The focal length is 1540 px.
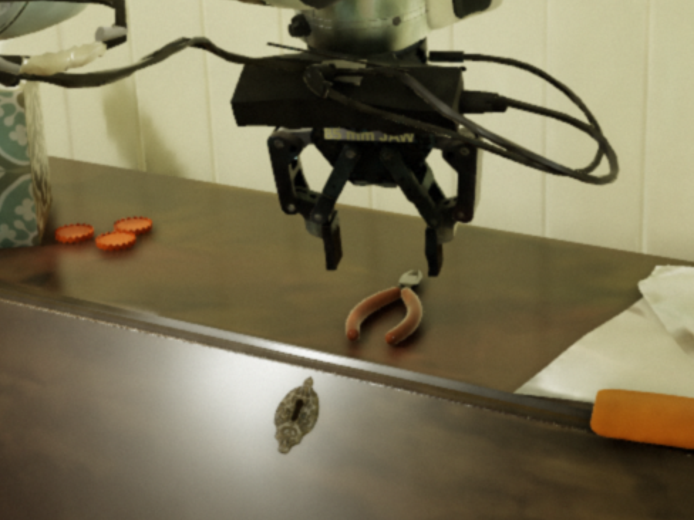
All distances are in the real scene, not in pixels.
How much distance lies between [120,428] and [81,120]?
48.9 centimetres

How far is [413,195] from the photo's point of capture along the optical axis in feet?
3.297

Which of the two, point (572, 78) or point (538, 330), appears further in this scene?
point (572, 78)

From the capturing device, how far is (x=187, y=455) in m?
1.045

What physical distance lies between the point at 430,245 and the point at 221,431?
0.189 m

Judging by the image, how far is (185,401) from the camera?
1.064 m

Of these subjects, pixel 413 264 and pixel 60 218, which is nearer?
pixel 413 264

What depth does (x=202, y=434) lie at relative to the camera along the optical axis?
104.7 cm

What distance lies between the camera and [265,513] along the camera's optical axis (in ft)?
3.289

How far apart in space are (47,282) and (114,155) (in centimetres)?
31.0

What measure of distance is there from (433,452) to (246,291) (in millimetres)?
245

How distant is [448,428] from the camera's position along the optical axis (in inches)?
38.46

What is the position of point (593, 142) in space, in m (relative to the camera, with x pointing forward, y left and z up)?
(1.218, -0.196, 0.093)

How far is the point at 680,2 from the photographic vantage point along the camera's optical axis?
1143mm

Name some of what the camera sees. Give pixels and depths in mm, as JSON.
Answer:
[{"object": "orange-red disc", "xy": [125, 239], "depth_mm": 1258}, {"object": "orange spatula", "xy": [686, 422], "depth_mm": 914}]

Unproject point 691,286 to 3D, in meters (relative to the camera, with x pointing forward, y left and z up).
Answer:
(1.109, -0.250, -0.019)

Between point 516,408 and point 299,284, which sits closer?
point 516,408

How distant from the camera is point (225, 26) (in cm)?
136.1
